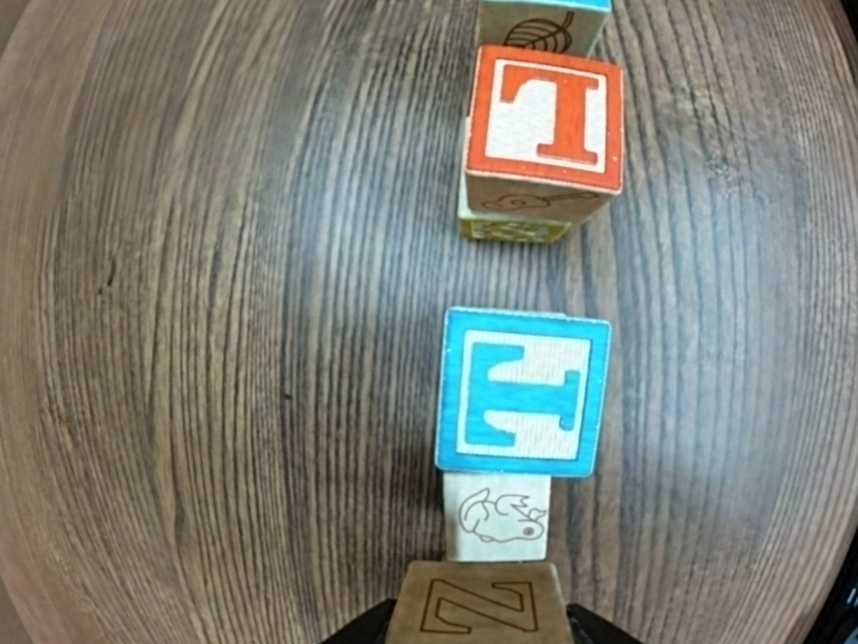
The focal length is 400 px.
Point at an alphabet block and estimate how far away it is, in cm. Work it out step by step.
Position in the image: (510, 409)
Edges: (440, 387), (602, 400)
Size in pixels = sqrt((602 - 440)^2 + (400 - 387)^2) = 163 px
Real size ≈ 2.9 cm
Distance from the camera = focal length * real size / size in pixels = 400 * 2.9 / 163 = 7.1 cm
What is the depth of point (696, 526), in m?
0.14
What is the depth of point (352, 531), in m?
0.14
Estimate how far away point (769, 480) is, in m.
0.14
